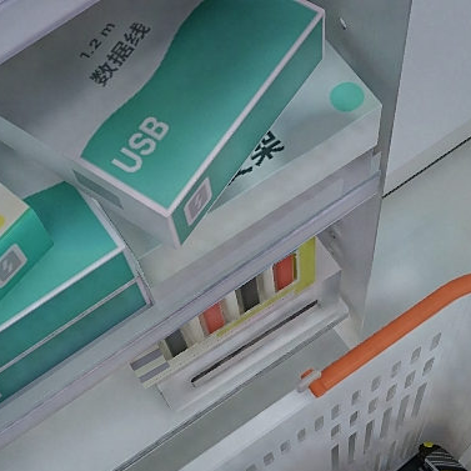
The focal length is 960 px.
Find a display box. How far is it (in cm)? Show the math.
Location: (180, 384)
Endpoints: (173, 414), (337, 264)
Span in pixels = √((337 - 173)² + (414 - 264)²) = 222 px
True span ≈ 14.2 cm
Depth = focal length · true span / span in pixels = 960 · 14.2 / 222 = 61.4 cm
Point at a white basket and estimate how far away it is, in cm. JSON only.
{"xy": [449, 405], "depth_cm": 71.6}
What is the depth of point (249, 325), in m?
0.557
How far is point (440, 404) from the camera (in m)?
0.715
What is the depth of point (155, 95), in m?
0.351
